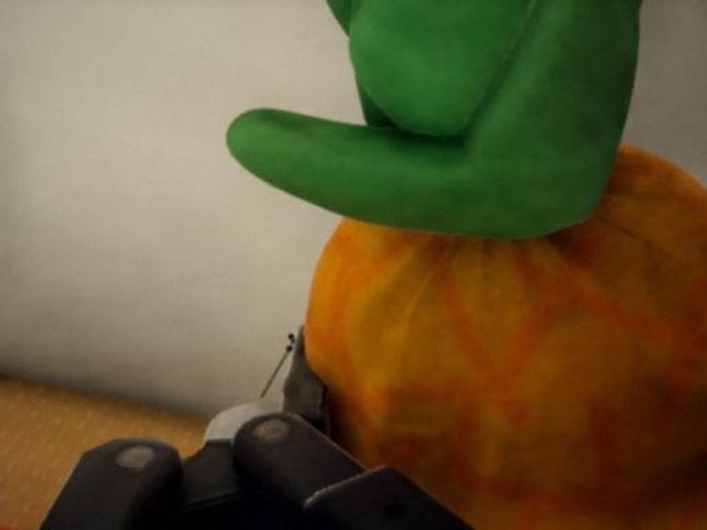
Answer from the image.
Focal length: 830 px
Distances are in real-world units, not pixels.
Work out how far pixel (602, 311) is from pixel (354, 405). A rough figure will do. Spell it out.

four centimetres

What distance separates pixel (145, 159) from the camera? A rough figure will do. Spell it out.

twenty centimetres

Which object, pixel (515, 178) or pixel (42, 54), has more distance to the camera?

pixel (42, 54)

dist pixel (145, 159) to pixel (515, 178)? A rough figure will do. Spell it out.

twelve centimetres

